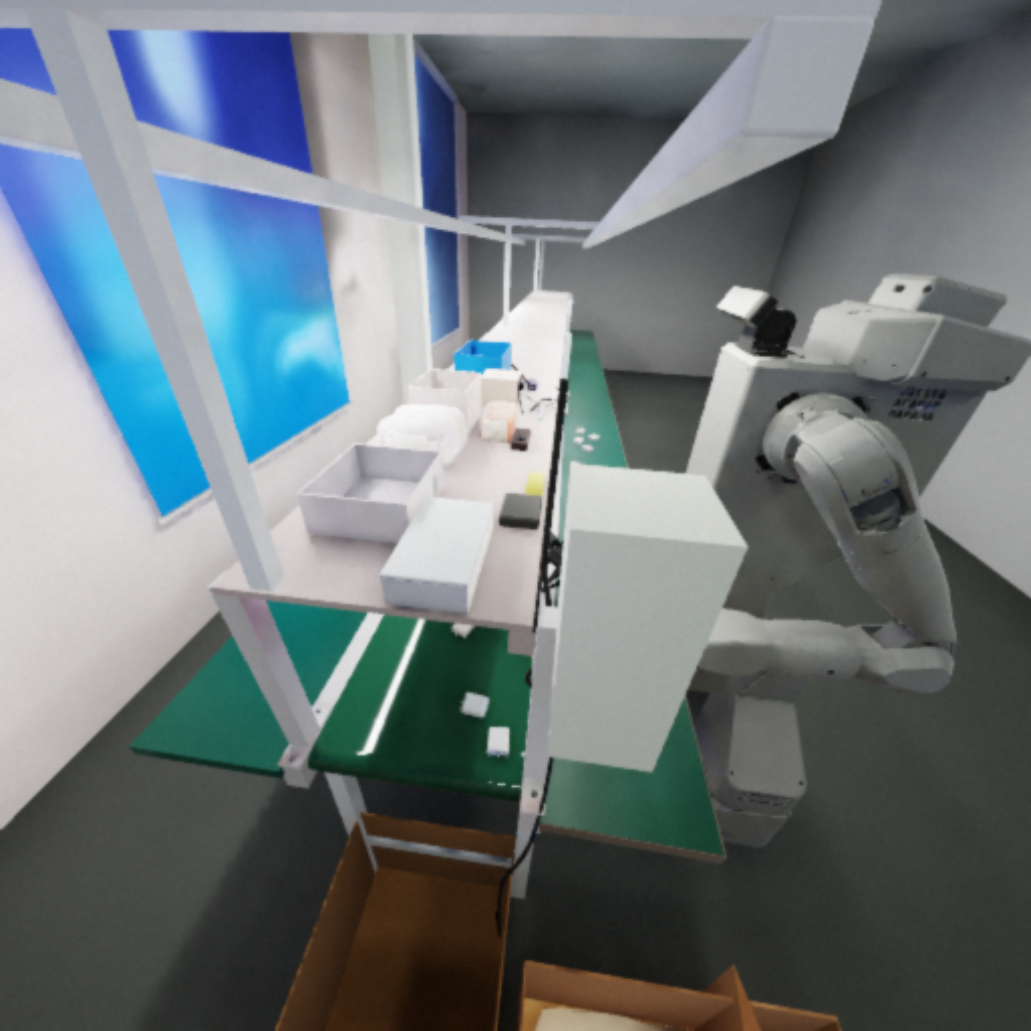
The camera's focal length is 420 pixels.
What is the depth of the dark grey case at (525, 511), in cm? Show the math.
Physical size ≈ 6.9 cm
Opposite edges: (501, 508), (541, 513)
Apparent size = √((541 - 501)² + (513 - 508)²) = 40 px
Depth = focal length × physical size / apparent size = 420 × 6.9 / 40 = 72.5 cm
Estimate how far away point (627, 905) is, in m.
1.19
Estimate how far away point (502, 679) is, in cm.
94.2
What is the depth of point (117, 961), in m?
1.05
